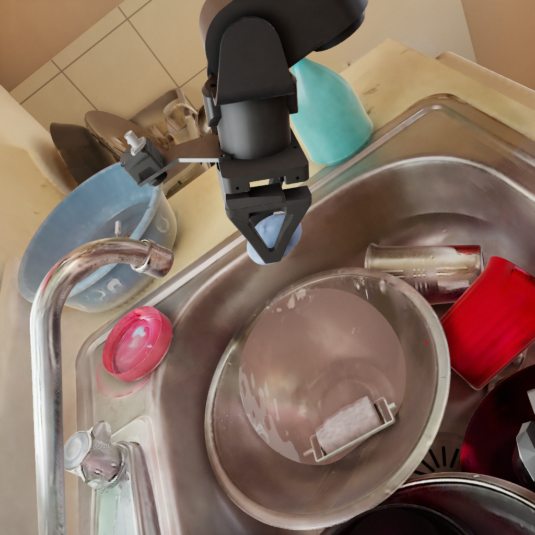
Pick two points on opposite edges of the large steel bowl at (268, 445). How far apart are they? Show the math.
True size ~ 27.3 cm
Edges: (229, 497), (426, 299)
Apparent size = sqrt((426 - 229)**2 + (497 - 299)**2) = 279 px
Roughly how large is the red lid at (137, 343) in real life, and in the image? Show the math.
True size ~ 8.6 cm
Edges: (113, 376), (161, 312)
Apparent size = sqrt((161 - 113)**2 + (376 - 312)**2) = 80 px
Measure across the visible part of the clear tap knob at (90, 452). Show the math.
True size ~ 5.8 cm
Edges: (78, 431), (109, 485)
Apparent size = sqrt((109 - 78)**2 + (485 - 431)**2) = 62 px
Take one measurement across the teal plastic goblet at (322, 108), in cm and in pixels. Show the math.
True size ~ 7.9 cm
Edges: (293, 125), (354, 91)
Apparent size = sqrt((354 - 293)**2 + (125 - 91)**2) = 70 px
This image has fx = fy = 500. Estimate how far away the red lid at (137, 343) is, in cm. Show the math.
Depth = focal length * true size / apparent size = 500 * 8.6 / 80 = 53.8 cm
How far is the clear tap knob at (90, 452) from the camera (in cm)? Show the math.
Depth = focal length * true size / apparent size = 500 * 5.8 / 62 = 46.8 cm
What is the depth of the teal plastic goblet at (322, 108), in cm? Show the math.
Depth = focal length * true size / apparent size = 500 * 7.9 / 70 = 56.4 cm
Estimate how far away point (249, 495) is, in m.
0.483
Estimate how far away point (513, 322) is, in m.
0.454
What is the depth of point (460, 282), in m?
0.531
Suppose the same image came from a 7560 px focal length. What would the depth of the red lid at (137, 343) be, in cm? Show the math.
Depth = focal length * true size / apparent size = 7560 * 8.6 / 80 = 812.7 cm
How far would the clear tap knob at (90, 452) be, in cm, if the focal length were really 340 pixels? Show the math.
Depth = focal length * true size / apparent size = 340 * 5.8 / 62 = 31.8 cm
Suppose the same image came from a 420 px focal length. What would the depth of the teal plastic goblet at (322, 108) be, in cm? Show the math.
Depth = focal length * true size / apparent size = 420 * 7.9 / 70 = 47.4 cm
